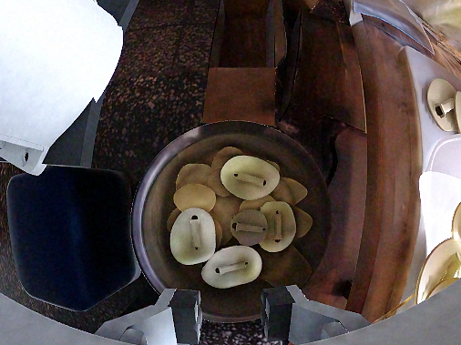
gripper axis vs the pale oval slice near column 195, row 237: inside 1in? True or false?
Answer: false
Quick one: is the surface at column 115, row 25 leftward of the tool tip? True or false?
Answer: true
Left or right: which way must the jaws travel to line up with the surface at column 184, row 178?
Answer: left
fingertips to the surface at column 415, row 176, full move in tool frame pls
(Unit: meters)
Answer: 0.16m to the right / 0.06m up / 0.04m forward
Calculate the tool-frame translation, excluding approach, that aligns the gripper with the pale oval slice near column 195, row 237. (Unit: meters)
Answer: 0.04m to the left / 0.02m down
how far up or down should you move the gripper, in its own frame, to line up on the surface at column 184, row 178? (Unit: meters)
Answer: 0.06m up
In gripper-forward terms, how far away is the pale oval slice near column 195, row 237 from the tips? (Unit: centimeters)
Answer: 21cm
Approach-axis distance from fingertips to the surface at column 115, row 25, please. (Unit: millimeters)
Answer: 37mm
